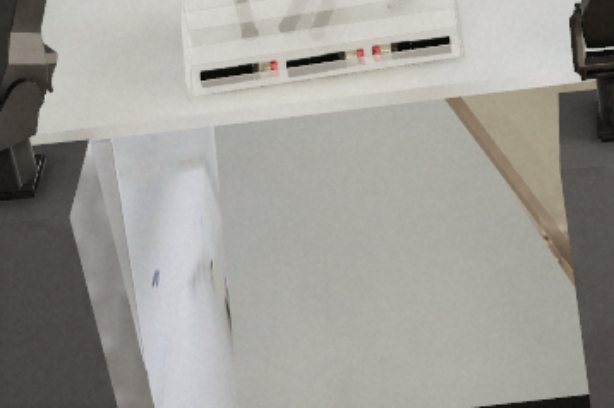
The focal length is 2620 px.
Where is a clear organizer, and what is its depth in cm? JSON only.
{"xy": [347, 23], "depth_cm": 271.4}
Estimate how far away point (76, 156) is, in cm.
264.8
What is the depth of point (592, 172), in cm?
251.1
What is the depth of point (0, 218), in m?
2.570
